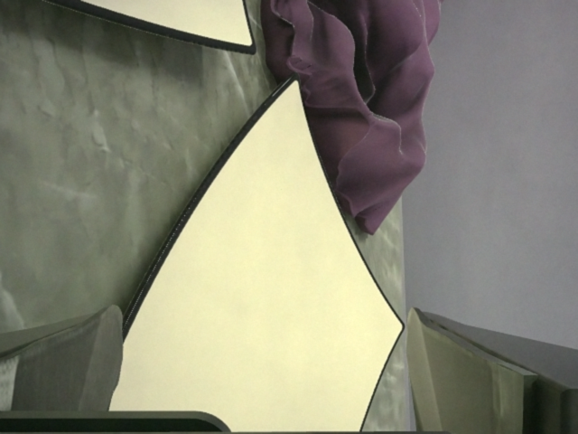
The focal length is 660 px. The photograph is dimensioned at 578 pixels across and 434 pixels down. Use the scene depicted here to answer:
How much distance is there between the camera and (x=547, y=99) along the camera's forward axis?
1.762ft

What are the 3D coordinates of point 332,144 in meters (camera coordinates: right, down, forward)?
(0.027, -0.045, 0.411)

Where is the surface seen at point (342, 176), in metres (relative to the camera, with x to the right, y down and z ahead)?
(0.035, -0.026, 0.430)

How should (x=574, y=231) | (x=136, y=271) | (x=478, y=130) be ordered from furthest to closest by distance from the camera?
(x=478, y=130)
(x=574, y=231)
(x=136, y=271)

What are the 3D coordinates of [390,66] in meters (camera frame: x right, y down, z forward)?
(0.067, -0.099, 0.433)

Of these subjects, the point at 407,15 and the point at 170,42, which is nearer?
the point at 170,42

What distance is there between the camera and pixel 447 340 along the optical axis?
11.9cm

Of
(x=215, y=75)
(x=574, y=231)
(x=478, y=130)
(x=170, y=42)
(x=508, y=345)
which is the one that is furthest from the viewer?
(x=478, y=130)

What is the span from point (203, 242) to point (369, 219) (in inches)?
7.91

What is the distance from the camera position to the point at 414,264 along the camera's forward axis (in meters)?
0.58

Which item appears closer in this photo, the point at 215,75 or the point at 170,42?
the point at 170,42

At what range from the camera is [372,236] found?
51.2cm

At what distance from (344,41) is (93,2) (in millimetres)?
183

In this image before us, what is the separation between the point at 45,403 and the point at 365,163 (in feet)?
1.07

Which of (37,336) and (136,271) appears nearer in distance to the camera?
(37,336)

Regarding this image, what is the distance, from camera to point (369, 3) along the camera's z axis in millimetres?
410

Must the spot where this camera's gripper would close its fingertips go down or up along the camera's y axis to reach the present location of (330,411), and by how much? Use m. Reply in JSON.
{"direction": "down", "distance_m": 0.080}

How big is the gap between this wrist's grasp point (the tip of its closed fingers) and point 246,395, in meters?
0.19

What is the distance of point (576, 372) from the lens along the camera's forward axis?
8.8cm

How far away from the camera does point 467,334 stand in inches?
4.72

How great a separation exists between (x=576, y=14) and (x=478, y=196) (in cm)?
16.5

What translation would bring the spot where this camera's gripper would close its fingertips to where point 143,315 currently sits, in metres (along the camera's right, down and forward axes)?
(-0.049, -0.002, 0.098)

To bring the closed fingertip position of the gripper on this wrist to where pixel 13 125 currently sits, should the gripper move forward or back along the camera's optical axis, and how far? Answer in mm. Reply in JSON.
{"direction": "forward", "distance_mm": 79}

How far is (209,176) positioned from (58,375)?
0.19 metres

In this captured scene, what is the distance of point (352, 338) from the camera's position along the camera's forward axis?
431mm

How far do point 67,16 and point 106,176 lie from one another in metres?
0.06

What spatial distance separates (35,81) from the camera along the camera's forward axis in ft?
0.80
